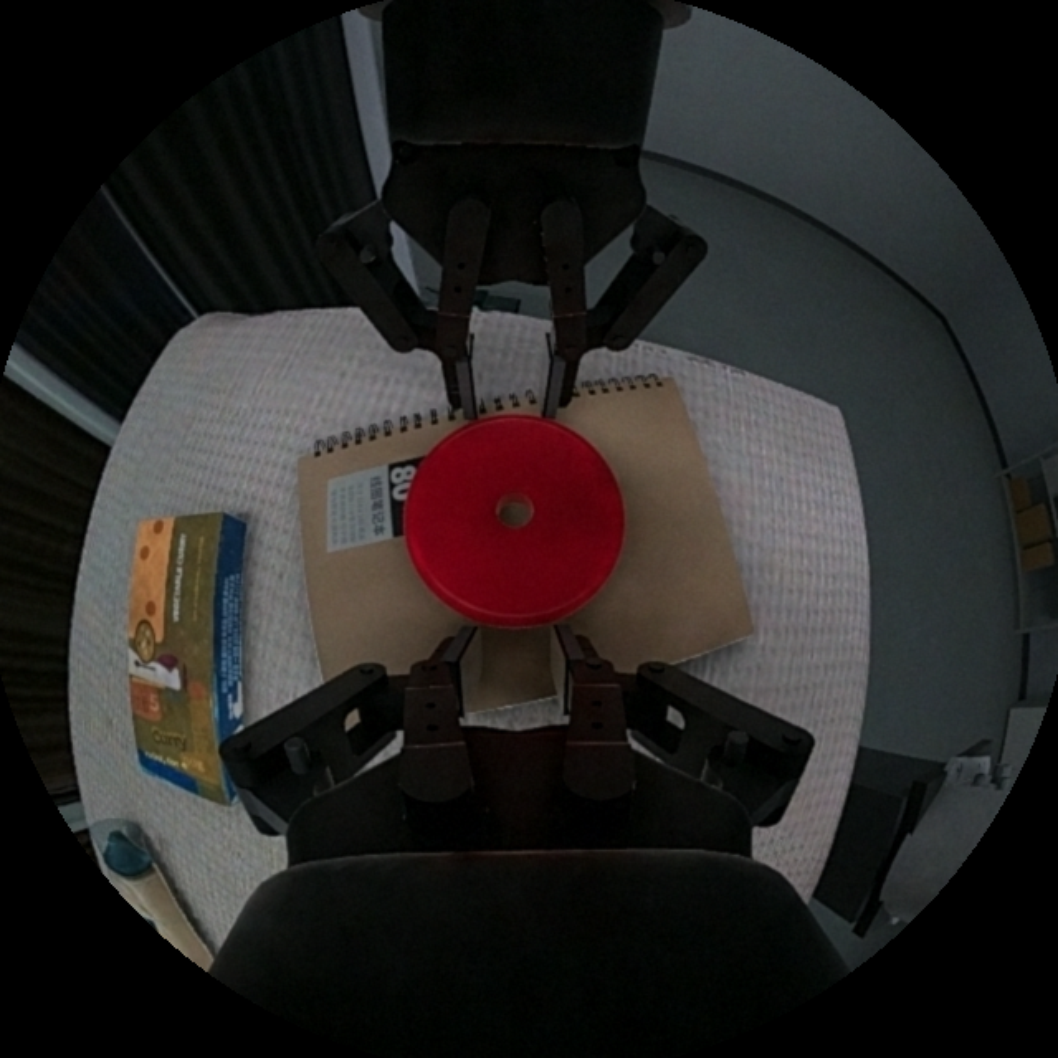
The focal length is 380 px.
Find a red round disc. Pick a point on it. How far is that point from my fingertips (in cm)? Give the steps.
Where the fingertips would meet: pixel (514, 652), depth ≈ 14.6 cm
Red round disc: pixel (476, 473), depth ≈ 15.9 cm
Forward = object depth - fingertip depth = 15.9 - 14.6 = 1.3 cm
Right of the fingertips ≈ -1.7 cm
Down from the fingertips ≈ -7.3 cm
Straight-line distance = √(forward² + right² + down²) = √(1.3² + (-1.7)² + (-7.3)²) = 7.6 cm
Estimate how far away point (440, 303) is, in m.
0.110
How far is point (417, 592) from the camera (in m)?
0.160
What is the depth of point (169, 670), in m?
0.126
